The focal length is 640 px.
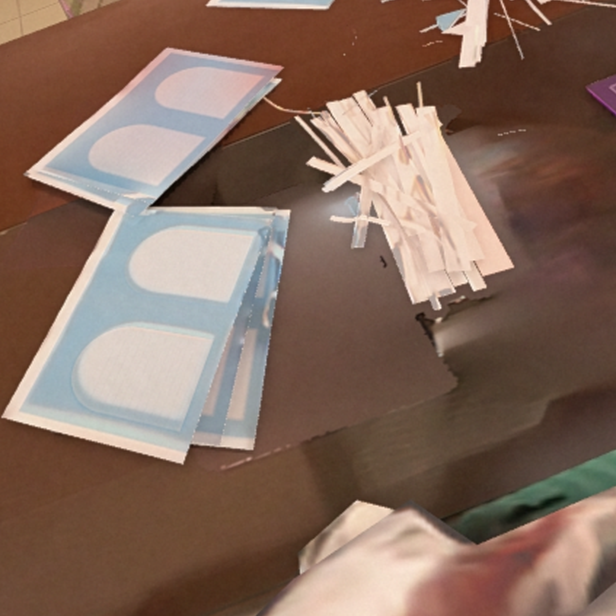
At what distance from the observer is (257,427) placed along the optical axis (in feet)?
1.332

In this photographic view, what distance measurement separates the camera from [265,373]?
43.1cm

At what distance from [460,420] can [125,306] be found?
0.258 m

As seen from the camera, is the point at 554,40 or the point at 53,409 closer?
the point at 53,409

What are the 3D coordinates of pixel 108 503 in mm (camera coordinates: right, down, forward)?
(-124, 122, 392)

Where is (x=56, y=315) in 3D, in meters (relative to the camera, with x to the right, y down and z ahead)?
(-0.198, 0.006, 0.502)

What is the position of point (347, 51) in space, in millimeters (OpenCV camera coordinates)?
(38, -249, 651)

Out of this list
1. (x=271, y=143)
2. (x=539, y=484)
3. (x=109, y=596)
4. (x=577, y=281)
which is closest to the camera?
(x=539, y=484)

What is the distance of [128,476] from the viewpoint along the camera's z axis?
40.0cm

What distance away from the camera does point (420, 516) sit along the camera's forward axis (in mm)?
279

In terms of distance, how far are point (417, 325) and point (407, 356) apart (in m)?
0.025

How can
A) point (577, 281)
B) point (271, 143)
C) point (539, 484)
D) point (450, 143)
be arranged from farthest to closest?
point (271, 143) → point (450, 143) → point (577, 281) → point (539, 484)

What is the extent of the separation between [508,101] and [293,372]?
1.011 feet

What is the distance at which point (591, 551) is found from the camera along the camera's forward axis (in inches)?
10.01

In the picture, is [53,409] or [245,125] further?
[245,125]

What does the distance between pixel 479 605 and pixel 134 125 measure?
21.02 inches

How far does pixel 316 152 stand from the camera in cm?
56.5

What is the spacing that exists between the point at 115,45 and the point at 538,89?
46.7 cm

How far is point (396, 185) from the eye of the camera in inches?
20.12

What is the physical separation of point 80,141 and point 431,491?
0.472 m

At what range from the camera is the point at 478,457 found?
1.203 feet

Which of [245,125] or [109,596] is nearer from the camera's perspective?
[109,596]

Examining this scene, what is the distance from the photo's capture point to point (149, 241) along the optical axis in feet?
1.717
